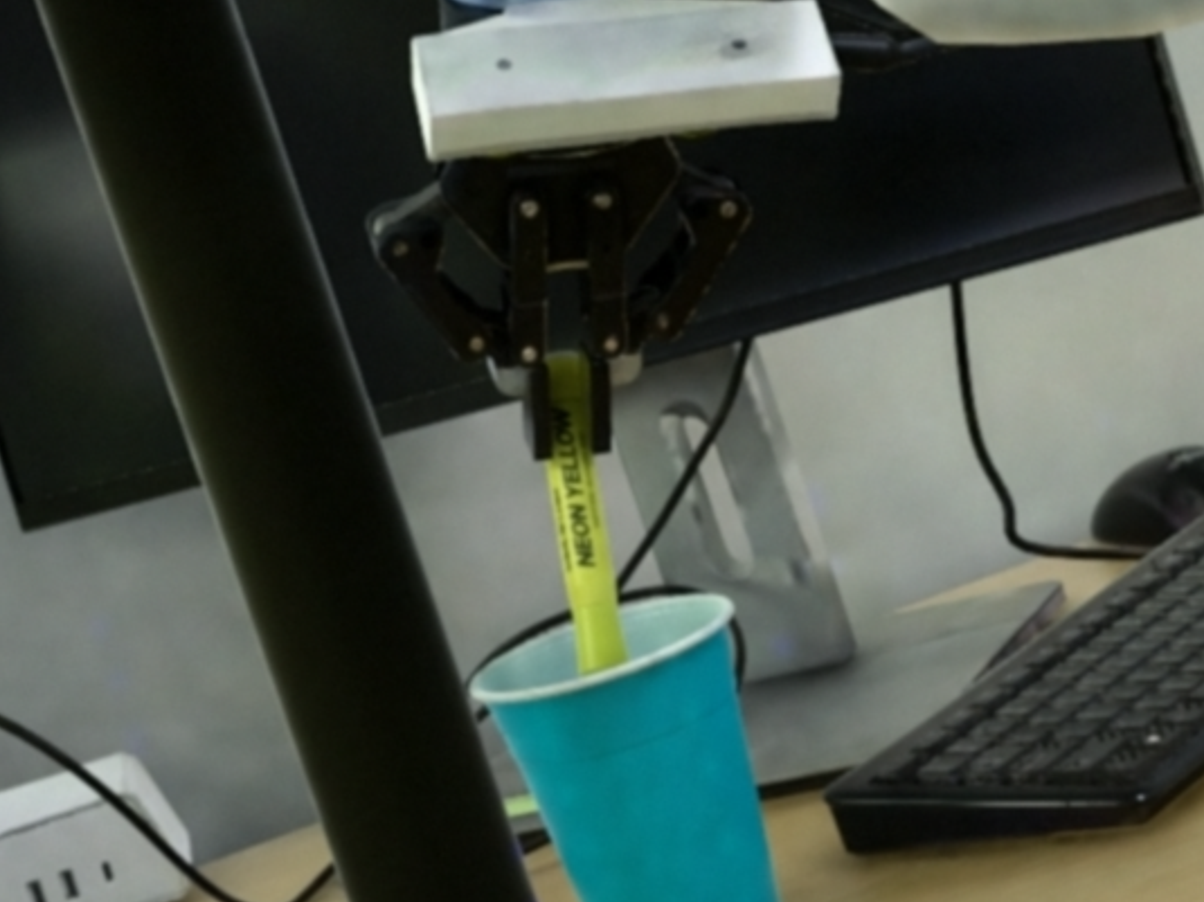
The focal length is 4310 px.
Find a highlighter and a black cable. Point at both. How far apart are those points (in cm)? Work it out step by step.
Highlighter: pixel (572, 522), depth ≈ 151.3 cm
Black cable: pixel (298, 900), depth ≈ 175.7 cm
Offset across the image ≈ 20.7 cm
Depth offset = 175.7 − 151.3 = 24.4 cm
Straight-line distance = √(offset across the image² + depth offset²) = √(20.7² + 24.4²) = 32.0 cm
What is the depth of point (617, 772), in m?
1.468
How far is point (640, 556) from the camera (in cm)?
179.6
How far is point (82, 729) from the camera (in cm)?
194.6
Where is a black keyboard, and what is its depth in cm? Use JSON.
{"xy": [1027, 752], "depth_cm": 156.1}
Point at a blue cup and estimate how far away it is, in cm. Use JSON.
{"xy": [671, 817], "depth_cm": 147.3}
